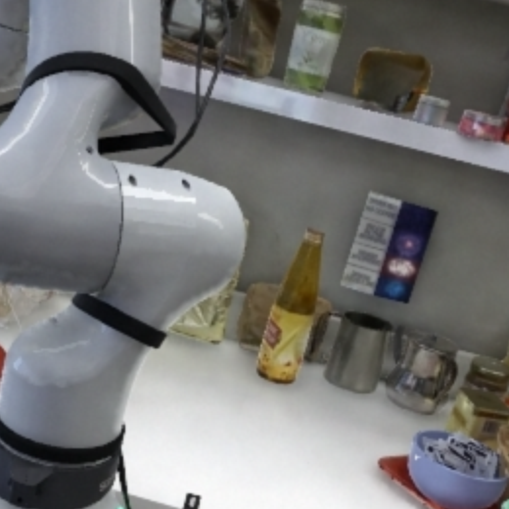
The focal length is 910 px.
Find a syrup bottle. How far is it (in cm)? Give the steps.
Pixel: (284, 325)
Endpoints: (273, 383), (310, 246)
Size in the image = √((310 - 273)² + (383 - 246)²) = 142 px
Real size ≈ 24.7 cm
Depth = focal length · real size / size in the image = 910 · 24.7 / 142 = 158.3 cm
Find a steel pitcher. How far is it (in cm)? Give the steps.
Pixel: (355, 357)
Endpoints: (333, 345), (383, 358)
Size in the image = √((383 - 333)² + (358 - 345)²) = 52 px
Real size ≈ 9.2 cm
Depth = focal length · real size / size in the image = 910 · 9.2 / 52 = 161.0 cm
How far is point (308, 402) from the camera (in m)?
1.551
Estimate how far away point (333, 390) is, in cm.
162.7
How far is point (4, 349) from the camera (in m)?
1.475
